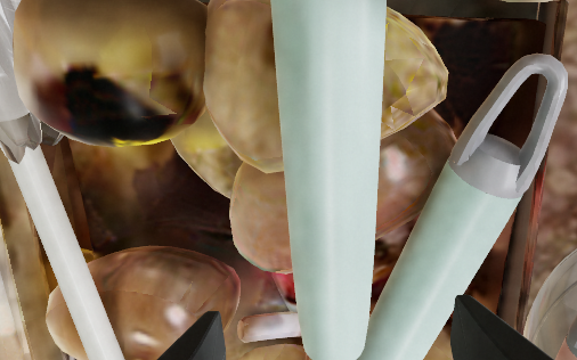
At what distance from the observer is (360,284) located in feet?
0.488

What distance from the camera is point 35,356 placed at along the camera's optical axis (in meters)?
0.362

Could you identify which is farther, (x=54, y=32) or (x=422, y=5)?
(x=422, y=5)

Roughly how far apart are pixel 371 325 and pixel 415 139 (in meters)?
0.076

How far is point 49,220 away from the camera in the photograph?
21.3 centimetres

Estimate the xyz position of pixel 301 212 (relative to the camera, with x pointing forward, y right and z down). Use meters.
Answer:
(0.135, 0.004, 0.009)

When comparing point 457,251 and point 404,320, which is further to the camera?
point 404,320

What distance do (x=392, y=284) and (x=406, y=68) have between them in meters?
0.083

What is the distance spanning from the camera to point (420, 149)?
170 millimetres

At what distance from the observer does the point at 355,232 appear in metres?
0.137

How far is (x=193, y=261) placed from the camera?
27.0 cm

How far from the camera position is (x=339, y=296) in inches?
5.83

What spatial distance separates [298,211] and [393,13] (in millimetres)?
67

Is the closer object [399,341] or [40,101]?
[40,101]

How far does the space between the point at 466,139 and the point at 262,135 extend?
0.061 m

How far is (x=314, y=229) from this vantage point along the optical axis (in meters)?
0.136

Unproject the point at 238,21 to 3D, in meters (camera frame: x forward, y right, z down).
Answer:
(0.146, -0.014, -0.045)
